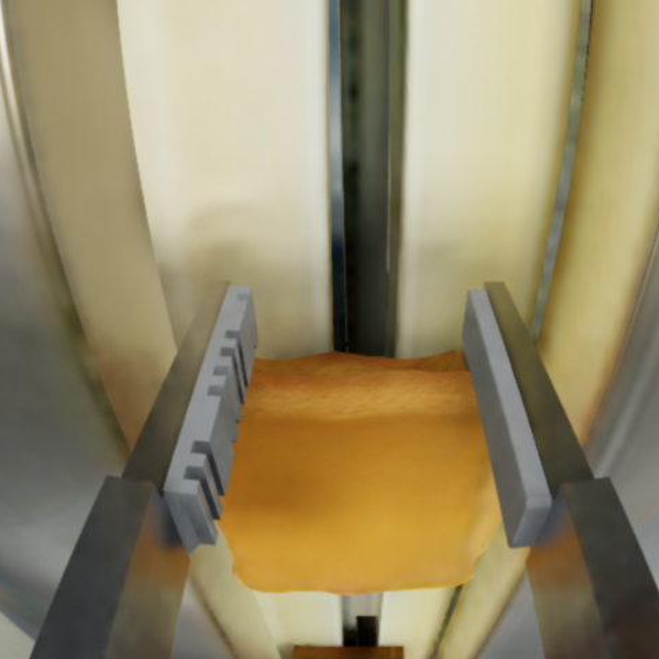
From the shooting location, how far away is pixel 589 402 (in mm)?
99

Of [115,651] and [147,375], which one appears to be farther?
[147,375]

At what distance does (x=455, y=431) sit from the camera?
4.41 inches

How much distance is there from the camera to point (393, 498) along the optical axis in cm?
12.8

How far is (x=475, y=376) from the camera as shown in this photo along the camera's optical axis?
8.6cm

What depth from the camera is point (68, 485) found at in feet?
0.39

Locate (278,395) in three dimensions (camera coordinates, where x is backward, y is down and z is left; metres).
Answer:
(-0.115, 0.014, 0.011)

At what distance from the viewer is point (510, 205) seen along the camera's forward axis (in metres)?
0.11

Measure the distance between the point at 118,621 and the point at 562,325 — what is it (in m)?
0.10

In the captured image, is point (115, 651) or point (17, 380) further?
point (17, 380)

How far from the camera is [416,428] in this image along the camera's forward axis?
0.11 m

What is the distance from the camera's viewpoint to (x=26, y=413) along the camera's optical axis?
4.06 inches

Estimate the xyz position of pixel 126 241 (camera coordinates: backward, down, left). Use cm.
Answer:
(-10.4, -1.6, 4.1)

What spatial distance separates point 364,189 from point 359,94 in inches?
0.94

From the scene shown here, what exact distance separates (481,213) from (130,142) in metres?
0.07

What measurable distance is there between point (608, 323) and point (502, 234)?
0.03 meters

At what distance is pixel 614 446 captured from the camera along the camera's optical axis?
3.99 inches

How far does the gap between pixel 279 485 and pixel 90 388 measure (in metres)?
0.05

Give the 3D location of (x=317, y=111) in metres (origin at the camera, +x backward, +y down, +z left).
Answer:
(-0.098, -0.041, 0.003)

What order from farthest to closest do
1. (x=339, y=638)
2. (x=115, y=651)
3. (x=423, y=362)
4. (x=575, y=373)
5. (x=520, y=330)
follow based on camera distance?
(x=339, y=638)
(x=423, y=362)
(x=575, y=373)
(x=520, y=330)
(x=115, y=651)

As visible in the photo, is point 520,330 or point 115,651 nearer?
point 115,651

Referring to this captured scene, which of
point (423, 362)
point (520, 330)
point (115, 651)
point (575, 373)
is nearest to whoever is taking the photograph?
point (115, 651)

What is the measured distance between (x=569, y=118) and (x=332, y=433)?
85 mm
